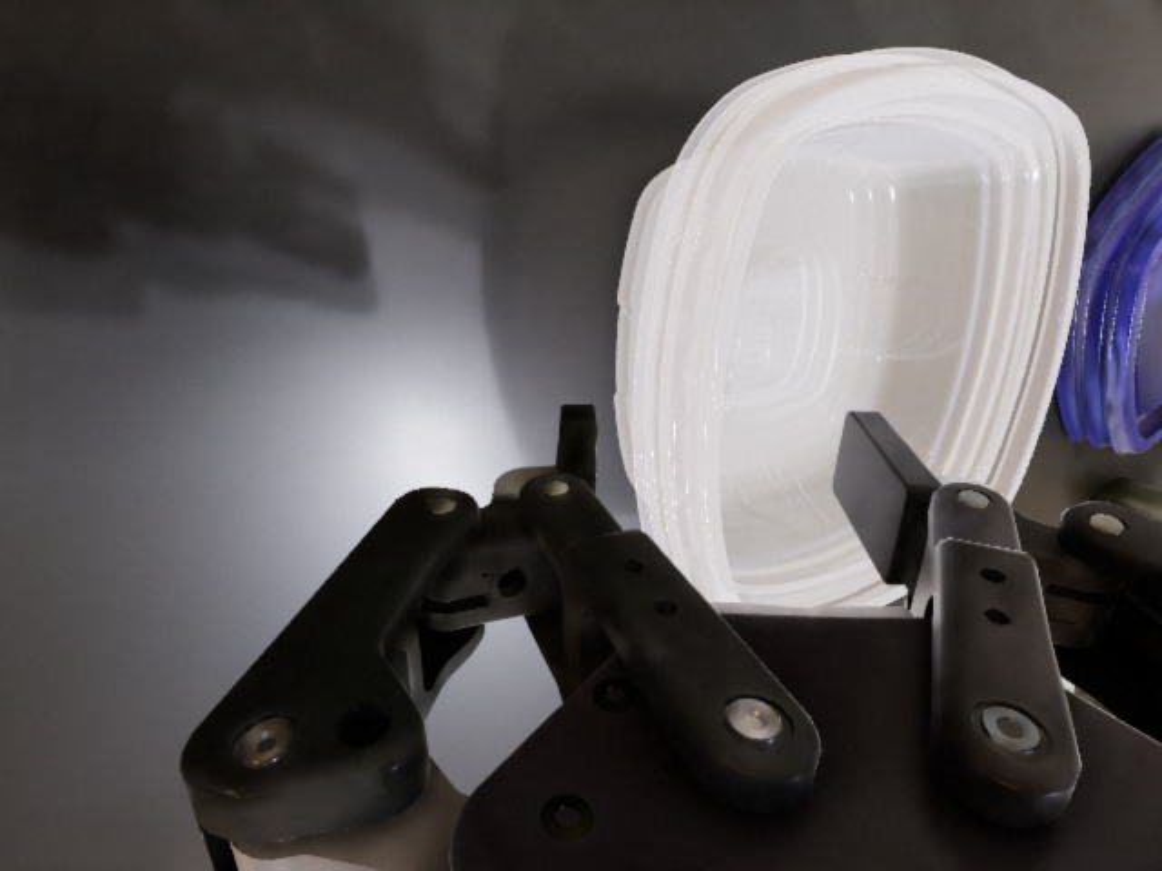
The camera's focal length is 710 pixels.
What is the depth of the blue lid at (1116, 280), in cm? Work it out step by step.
True size ≈ 13.9 cm
Edge pixels: (1087, 429), (1133, 198)
Apparent size = √((1133 − 1087)² + (429 − 198)²) = 236 px
Depth = focal length × true size ÷ apparent size = 710 × 13.9 ÷ 236 = 41.8 cm
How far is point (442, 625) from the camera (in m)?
0.118
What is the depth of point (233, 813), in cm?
6.9
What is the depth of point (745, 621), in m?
0.094
